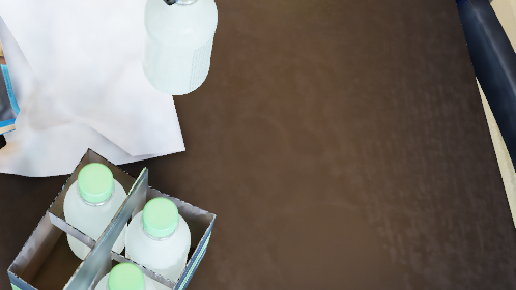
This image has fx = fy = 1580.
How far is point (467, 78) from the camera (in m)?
1.340
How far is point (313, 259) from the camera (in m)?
1.278
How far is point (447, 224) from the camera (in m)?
1.293
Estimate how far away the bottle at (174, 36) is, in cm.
107.6
